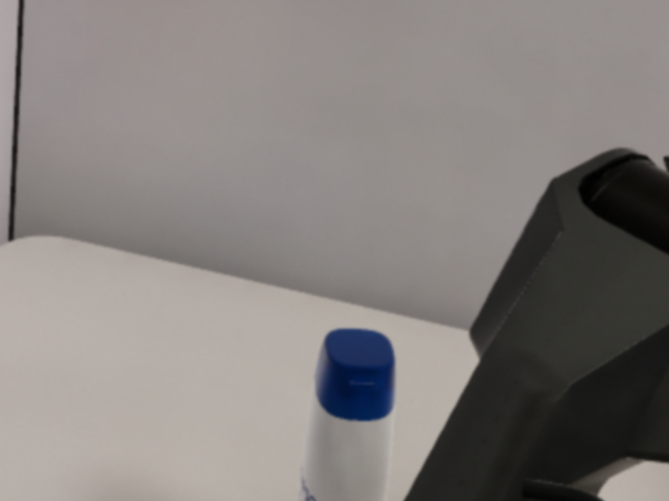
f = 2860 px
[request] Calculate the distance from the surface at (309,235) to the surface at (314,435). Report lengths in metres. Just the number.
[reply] 0.33
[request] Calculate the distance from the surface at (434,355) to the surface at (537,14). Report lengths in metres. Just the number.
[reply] 0.20
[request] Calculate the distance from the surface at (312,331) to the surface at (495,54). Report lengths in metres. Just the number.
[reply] 0.18
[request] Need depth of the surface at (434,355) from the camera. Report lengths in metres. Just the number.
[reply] 1.52
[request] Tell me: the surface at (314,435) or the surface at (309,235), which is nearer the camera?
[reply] surface at (314,435)
